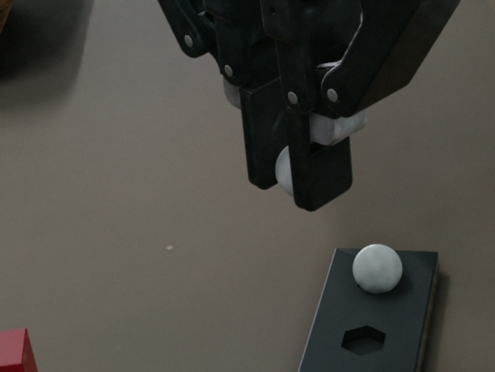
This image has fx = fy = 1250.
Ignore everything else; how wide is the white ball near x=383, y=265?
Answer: 2.0 cm
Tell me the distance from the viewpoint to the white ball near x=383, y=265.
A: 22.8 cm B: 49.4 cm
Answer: B
